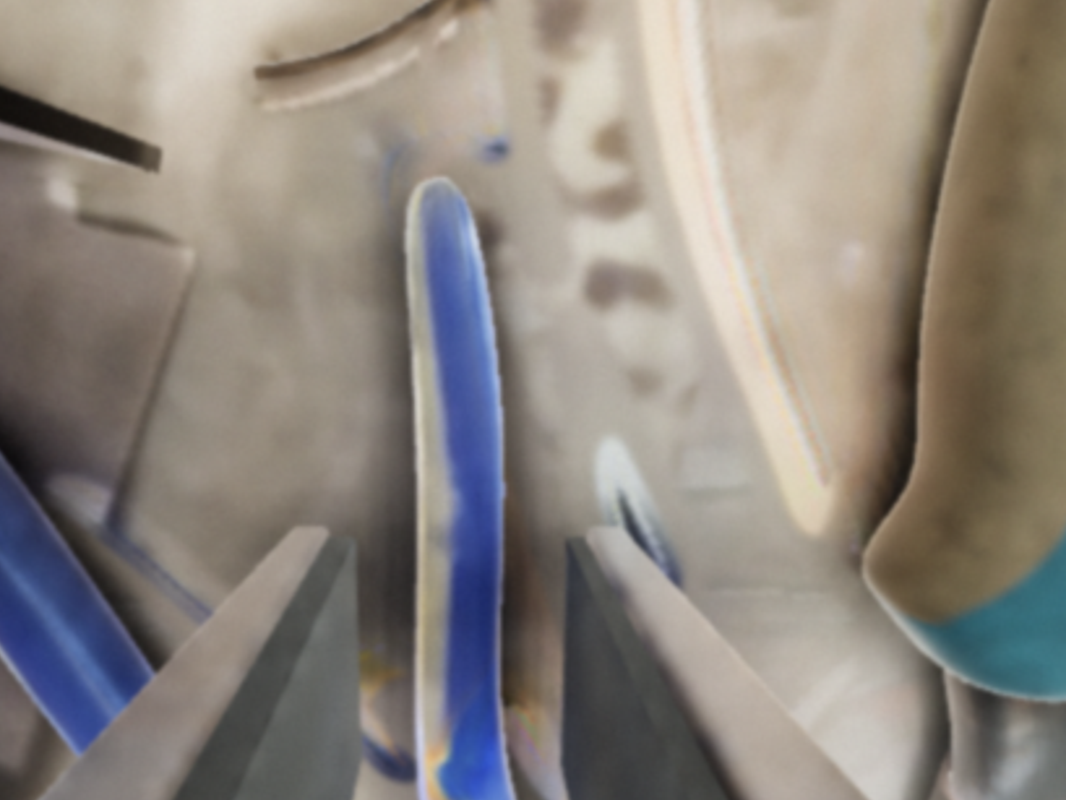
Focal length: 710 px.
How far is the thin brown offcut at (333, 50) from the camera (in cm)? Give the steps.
True size ≈ 2.3 cm
Opposite edges: (263, 80), (453, 2)
Size in pixels = √((453 − 263)² + (80 − 2)²) = 205 px
Distance = focal length × true size ÷ size in pixels = 710 × 2.3 ÷ 205 = 8.0 cm
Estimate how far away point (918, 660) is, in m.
0.088
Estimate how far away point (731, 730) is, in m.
0.041
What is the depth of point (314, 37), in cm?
8.2
